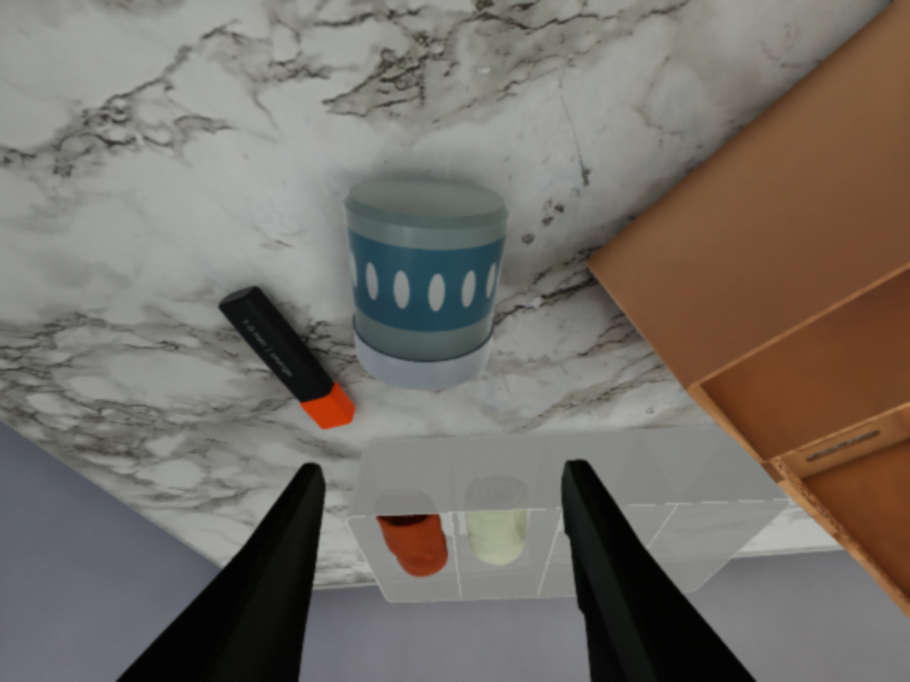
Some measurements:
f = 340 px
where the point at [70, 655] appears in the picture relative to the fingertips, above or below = Below
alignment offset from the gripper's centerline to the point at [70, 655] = 321 mm left, then 273 mm down
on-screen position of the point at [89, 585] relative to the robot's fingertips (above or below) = Below
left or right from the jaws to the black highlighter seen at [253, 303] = Left
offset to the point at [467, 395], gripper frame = 13 mm right, then 45 mm down, then 115 mm forward
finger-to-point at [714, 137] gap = 178 mm
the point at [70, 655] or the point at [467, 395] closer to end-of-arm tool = The point at [467, 395]
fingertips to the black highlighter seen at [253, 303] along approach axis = 85 mm
